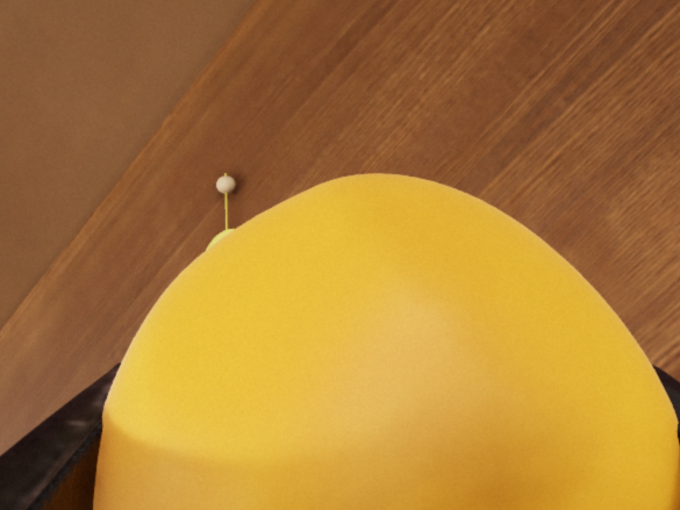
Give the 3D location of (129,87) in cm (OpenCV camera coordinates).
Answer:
(-14.0, -11.3, 51.2)

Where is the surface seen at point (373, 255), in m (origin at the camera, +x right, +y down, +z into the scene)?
(0.003, 0.000, 0.070)

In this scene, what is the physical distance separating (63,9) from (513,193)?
11.29 inches

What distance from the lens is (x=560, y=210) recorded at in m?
0.342

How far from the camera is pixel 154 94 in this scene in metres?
0.526

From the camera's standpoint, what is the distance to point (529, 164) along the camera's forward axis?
1.168 feet

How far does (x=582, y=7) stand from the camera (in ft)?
1.159

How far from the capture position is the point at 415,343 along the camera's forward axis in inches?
2.53

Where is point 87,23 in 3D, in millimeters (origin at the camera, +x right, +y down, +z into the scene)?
(-153, -141, 465)

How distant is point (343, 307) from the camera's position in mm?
67

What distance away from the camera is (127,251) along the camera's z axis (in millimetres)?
542

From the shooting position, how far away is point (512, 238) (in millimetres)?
76

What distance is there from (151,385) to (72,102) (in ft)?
1.535

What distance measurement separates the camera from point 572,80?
350 mm
